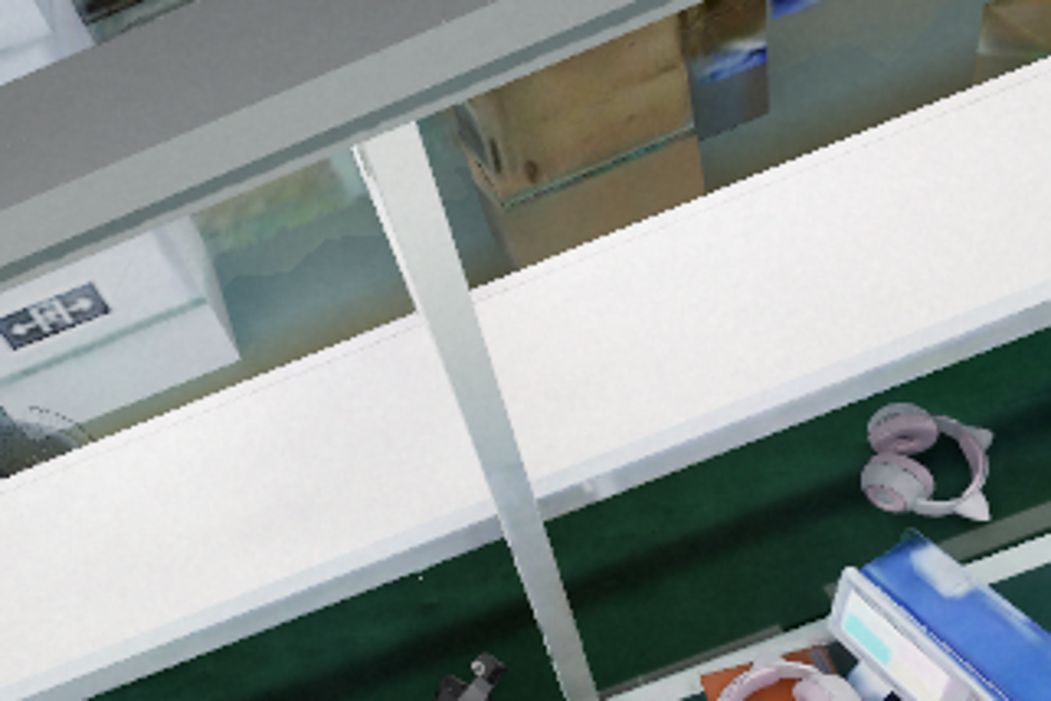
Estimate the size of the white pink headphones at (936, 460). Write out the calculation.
True span ≈ 17.1 cm
Opposite edges: (874, 456), (988, 465)
Span in pixels = √((988 - 874)² + (465 - 456)²) = 114 px
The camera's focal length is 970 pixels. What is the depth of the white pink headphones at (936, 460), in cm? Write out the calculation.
Distance from the camera = focal length × true span / span in pixels = 970 × 17.1 / 114 = 145.5 cm
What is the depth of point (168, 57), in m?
0.491
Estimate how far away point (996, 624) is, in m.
1.186
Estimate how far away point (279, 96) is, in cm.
42.7
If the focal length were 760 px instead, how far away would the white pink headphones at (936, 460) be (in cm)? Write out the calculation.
Distance from the camera = focal length × true span / span in pixels = 760 × 17.1 / 114 = 114.0 cm
